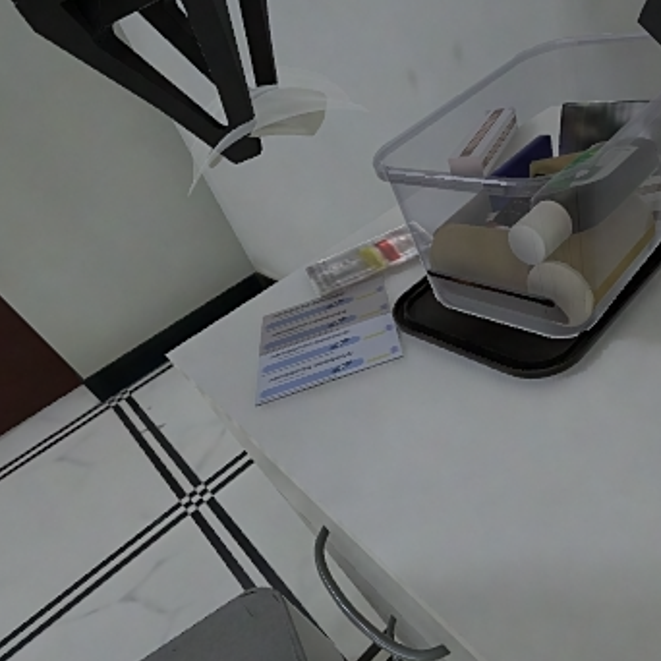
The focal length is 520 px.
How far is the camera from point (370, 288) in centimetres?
36.7

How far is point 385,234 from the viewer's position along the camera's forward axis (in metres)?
0.418

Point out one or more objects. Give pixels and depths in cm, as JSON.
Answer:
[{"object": "clear plastic kit box", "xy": [540, 236], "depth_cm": 21.5}, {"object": "white square sheet", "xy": [292, 101], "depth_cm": 24.4}, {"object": "black case lid", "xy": [441, 321], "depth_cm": 30.5}, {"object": "clear flat packet", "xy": [393, 252], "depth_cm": 38.8}]

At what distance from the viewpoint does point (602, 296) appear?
239mm

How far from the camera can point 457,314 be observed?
1.000 feet

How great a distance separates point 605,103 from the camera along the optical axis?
0.319 m

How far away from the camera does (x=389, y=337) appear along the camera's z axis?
31.4 cm

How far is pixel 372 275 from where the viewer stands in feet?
1.229

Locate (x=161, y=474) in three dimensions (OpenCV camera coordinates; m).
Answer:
(-0.348, 0.359, 1.353)

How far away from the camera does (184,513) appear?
1214 millimetres
